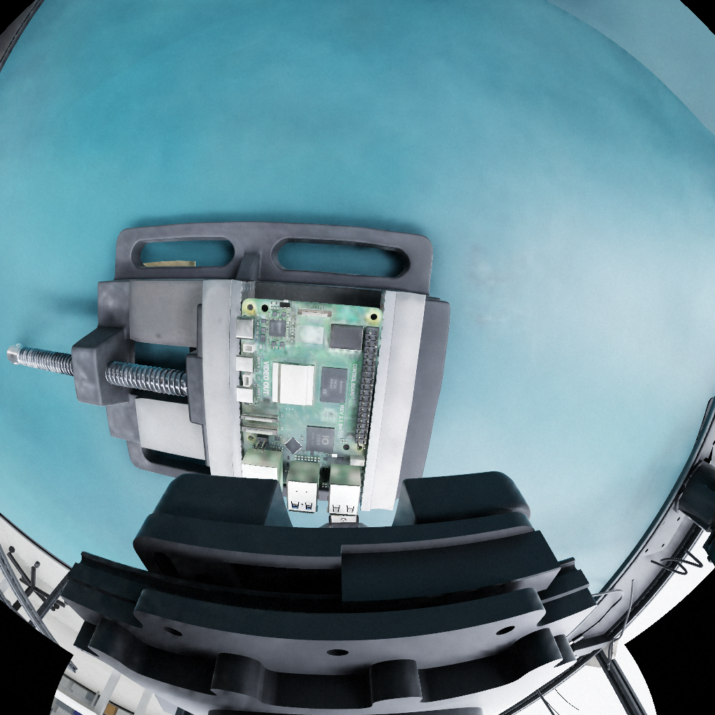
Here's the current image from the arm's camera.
Using depth, how far is the point at [196, 85] from the green circuit board @ [309, 374]? A rough figure will do.
21cm.
Kindly provide the distance between the point at [605, 463] and the point at [144, 289]. A rough figure will do.
35cm.
Depth to the point at [364, 468], please. A rough figure will do.
15cm.
What distance separates the green circuit board @ [309, 374] from the camera? A rough figure will do.
13cm.
Need to know if the point at [347, 378] is further from the camera than the point at [363, 258].
No.
Check whether the distance from the camera to the point at [206, 399] is below 20cm.
Yes.
How much distance separates the camera from the point at [605, 463]? A rough figure will do.
21cm.
Report the depth value at the point at [196, 85]. A rough figure will do.
15cm.
